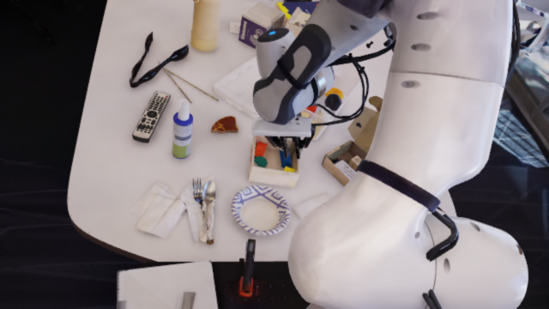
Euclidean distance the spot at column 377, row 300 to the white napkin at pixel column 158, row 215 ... 0.735 meters
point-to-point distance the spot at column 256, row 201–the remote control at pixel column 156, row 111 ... 0.408 meters
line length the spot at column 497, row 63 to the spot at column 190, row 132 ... 0.832 meters
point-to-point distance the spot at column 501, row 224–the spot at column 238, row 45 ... 1.742 meters
